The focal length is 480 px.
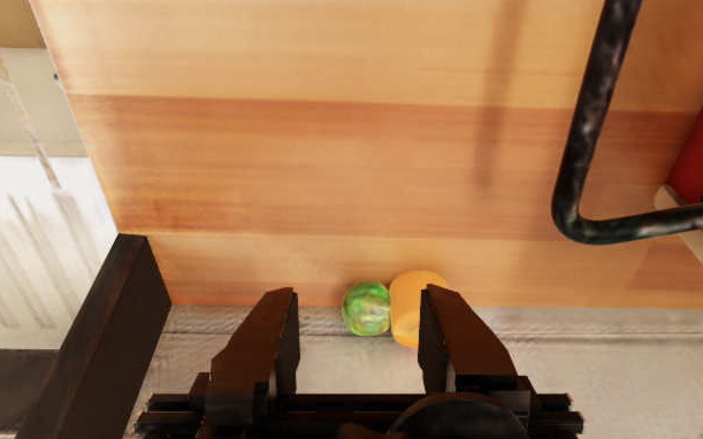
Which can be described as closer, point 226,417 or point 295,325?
point 226,417

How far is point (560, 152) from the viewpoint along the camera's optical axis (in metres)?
0.181

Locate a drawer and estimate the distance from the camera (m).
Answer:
(701, 182), 0.169 m

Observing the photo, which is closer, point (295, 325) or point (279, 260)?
point (295, 325)

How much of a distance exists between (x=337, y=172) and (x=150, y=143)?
70 millimetres

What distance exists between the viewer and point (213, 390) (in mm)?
101

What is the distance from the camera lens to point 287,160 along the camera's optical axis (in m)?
0.183

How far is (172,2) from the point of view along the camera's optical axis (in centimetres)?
14.8

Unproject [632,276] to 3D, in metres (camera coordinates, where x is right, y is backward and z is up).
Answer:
(0.130, -0.223, -0.026)

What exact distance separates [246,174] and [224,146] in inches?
0.55

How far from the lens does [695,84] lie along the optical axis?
16.4 centimetres

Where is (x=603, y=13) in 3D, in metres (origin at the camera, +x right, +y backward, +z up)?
(0.060, -0.114, 0.049)

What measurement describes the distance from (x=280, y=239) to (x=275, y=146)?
46 mm

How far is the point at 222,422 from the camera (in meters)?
0.101

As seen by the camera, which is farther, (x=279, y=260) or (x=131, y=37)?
(x=279, y=260)

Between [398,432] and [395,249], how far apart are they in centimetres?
12.3

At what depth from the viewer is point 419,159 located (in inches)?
7.21

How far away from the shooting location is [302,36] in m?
0.154
